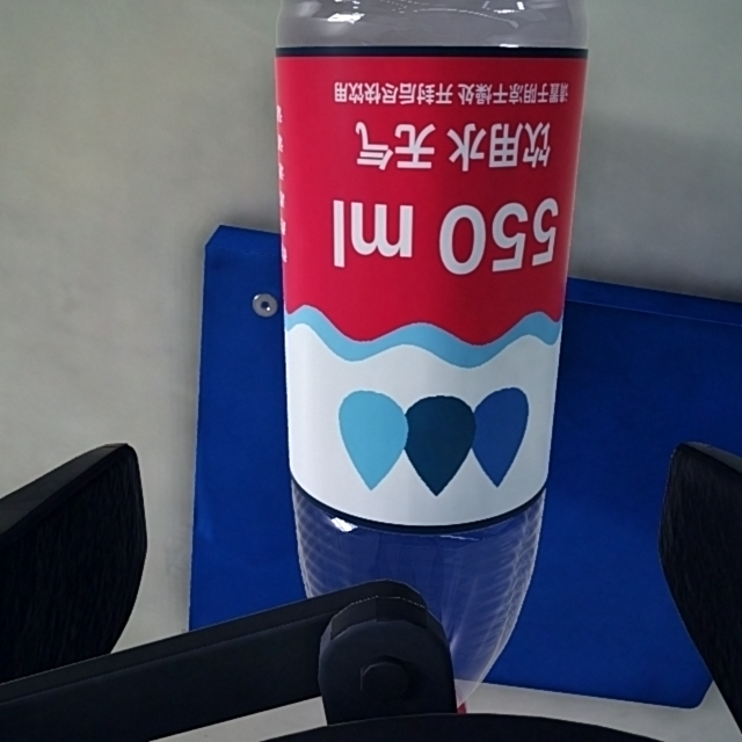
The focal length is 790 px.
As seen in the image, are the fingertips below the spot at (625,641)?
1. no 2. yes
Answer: 1
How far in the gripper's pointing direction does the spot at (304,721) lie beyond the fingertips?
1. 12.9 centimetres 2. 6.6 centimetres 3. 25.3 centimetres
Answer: 1
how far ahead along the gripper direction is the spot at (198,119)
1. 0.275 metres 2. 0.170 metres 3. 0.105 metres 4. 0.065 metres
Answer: 3
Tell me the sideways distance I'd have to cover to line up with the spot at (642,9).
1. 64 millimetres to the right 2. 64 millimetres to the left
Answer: 1
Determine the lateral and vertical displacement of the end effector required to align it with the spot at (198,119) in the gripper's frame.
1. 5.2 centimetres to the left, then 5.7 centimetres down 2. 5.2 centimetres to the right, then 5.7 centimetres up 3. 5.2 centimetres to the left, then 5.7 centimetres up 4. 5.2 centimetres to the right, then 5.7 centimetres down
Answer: 3
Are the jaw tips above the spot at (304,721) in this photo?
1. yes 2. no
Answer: 1
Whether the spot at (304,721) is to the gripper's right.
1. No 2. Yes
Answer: 1
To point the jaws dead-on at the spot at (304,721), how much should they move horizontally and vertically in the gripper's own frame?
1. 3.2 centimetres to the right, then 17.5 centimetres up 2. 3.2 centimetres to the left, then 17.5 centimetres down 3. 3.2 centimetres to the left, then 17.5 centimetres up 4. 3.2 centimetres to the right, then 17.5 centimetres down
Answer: 2
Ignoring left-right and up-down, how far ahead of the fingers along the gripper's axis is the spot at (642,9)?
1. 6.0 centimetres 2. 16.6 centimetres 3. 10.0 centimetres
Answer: 3
